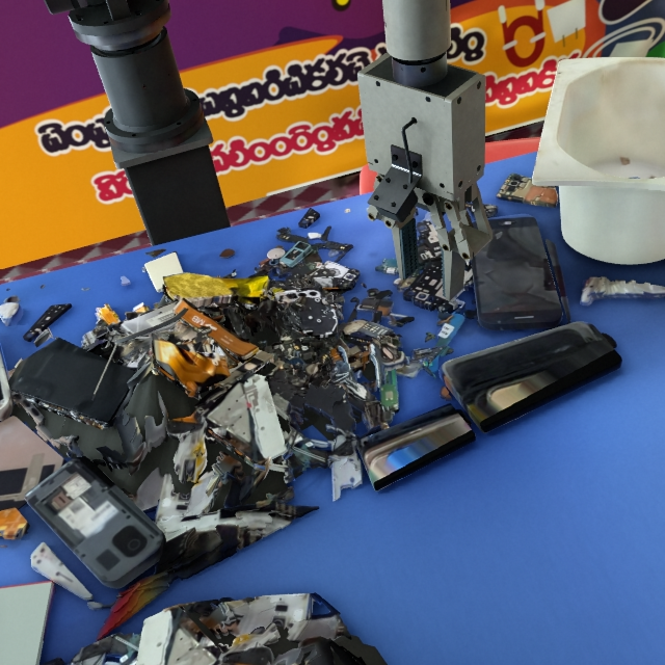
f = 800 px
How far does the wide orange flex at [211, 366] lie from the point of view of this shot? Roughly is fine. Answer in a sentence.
From where the picture was taken, the wide orange flex at [211, 366] is about 0.61 metres away.
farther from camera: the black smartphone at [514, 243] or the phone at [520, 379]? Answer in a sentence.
Out of the black smartphone at [514, 243] and the phone at [520, 379], the one further from the camera is the black smartphone.
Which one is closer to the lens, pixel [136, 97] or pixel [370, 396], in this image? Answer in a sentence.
Comparing pixel [136, 97] and pixel [370, 396], the smaller distance from the camera belongs to pixel [370, 396].
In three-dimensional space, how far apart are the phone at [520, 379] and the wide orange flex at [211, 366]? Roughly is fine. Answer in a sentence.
A straight line from the phone at [520, 379] to the wide orange flex at [211, 366] would be 0.24 metres long.
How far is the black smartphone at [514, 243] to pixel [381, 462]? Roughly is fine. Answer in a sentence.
A straight line from the black smartphone at [514, 243] to pixel [381, 462] would be 0.27 metres long.
